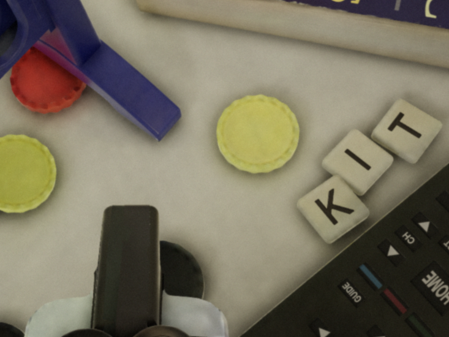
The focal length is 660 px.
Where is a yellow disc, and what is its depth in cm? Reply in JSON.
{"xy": [242, 133], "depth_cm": 25.9}
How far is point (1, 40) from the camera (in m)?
0.236
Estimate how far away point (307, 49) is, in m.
0.274
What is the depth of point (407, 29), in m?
0.246
